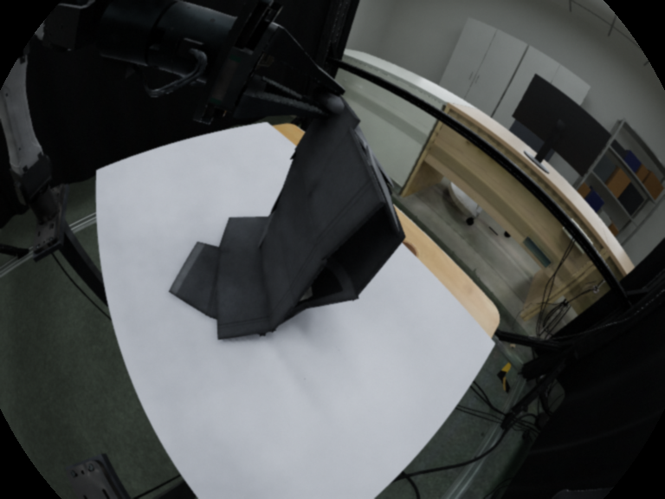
### What distance separates pixel (x=323, y=342) from the camera, in inches?
Roughly 12.8 inches.

### Which one is more distant from the lens: pixel (x=412, y=171) or pixel (x=166, y=317)?
Pixel (x=412, y=171).

### Estimate the distance between the camera and pixel (x=352, y=69). In inches, please.
Roughly 45.7 inches.

